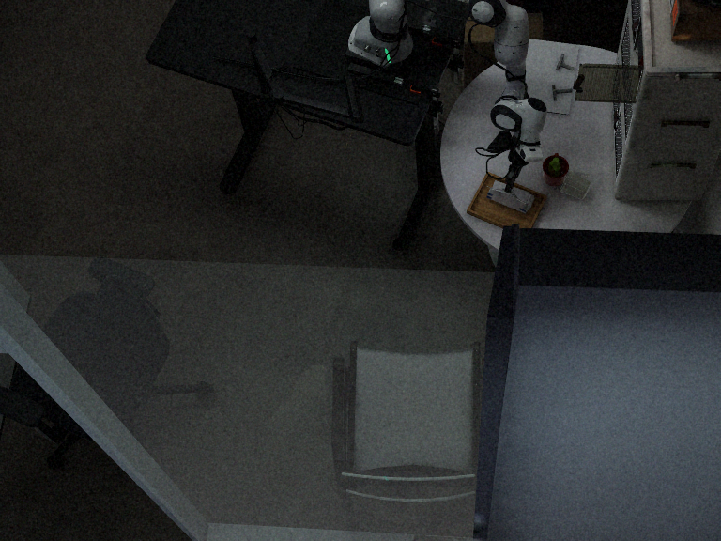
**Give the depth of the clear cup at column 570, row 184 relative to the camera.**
Around 4.29 m

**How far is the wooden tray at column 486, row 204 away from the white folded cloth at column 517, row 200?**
Around 0.12 m

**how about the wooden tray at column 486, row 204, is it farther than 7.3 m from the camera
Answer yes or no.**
No

